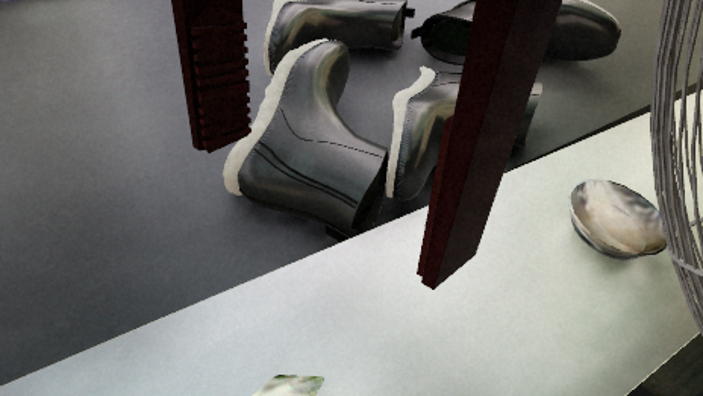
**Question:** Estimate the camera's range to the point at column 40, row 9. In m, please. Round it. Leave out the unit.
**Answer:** 0.76

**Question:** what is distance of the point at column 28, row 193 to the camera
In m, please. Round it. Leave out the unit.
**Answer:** 0.49

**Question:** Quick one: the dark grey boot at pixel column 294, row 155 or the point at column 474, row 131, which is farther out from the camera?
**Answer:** dark grey boot at pixel column 294, row 155

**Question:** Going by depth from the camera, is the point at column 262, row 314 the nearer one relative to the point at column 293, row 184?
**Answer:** Yes

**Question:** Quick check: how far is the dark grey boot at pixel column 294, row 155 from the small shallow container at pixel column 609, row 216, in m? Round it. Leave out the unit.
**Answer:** 0.29

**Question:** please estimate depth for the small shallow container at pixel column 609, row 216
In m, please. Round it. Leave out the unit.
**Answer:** 0.44

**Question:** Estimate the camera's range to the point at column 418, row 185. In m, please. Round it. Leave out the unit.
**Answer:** 0.46

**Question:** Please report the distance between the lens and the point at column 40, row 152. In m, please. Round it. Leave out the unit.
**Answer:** 0.53

